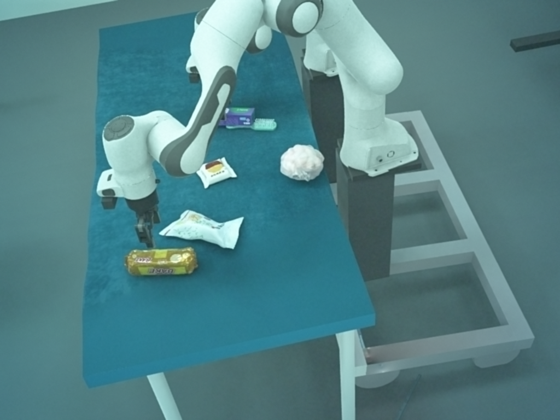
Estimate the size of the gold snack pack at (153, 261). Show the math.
Real span ≈ 19.1 cm
Opposite edges: (124, 263), (196, 260)
Span in pixels = √((196 − 124)² + (263 − 260)²) = 72 px
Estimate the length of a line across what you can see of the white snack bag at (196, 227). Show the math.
Real span ≈ 18.6 cm
Opposite edges: (170, 224), (238, 233)
Span in pixels = √((238 − 170)² + (233 − 224)²) = 69 px
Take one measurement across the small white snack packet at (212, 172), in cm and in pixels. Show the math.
Real span ≈ 9.2 cm
Opposite edges: (200, 177), (230, 166)
Span in pixels = √((230 − 200)² + (177 − 166)²) = 32 px
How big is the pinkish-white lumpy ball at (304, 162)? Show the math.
Real span ≈ 11.7 cm
Opposite edges: (281, 160), (322, 164)
Span in pixels = √((322 − 281)² + (164 − 160)²) = 41 px
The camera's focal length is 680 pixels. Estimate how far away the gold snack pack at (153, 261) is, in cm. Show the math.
Depth = focal length × real span / span in pixels = 680 × 19.1 / 72 = 180.4 cm
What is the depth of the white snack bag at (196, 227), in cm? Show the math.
Depth = focal length × real span / span in pixels = 680 × 18.6 / 69 = 183.3 cm
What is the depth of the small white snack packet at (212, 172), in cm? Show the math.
Depth = focal length × real span / span in pixels = 680 × 9.2 / 32 = 195.5 cm
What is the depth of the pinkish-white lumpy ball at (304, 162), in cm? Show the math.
Depth = focal length × real span / span in pixels = 680 × 11.7 / 41 = 194.0 cm
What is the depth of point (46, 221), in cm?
294.6
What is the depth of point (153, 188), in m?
1.532
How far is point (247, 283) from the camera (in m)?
1.714
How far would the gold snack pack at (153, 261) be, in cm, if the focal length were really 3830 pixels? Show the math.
Depth = focal length × real span / span in pixels = 3830 × 19.1 / 72 = 1016.0 cm
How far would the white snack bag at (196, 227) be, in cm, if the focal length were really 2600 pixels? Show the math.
Depth = focal length × real span / span in pixels = 2600 × 18.6 / 69 = 700.9 cm
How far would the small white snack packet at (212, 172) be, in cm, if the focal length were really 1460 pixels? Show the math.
Depth = focal length × real span / span in pixels = 1460 × 9.2 / 32 = 419.7 cm
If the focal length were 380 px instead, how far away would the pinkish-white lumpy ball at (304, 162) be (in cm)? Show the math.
Depth = focal length × real span / span in pixels = 380 × 11.7 / 41 = 108.4 cm
